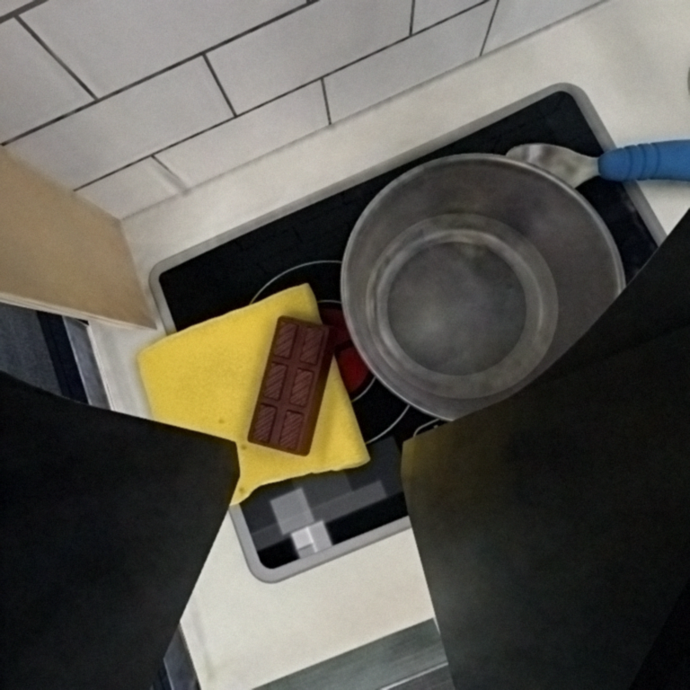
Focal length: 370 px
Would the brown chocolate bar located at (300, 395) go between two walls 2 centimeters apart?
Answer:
No
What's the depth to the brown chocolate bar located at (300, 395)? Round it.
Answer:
Approx. 19 centimeters
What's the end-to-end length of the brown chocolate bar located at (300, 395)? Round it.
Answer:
Approx. 7 centimeters
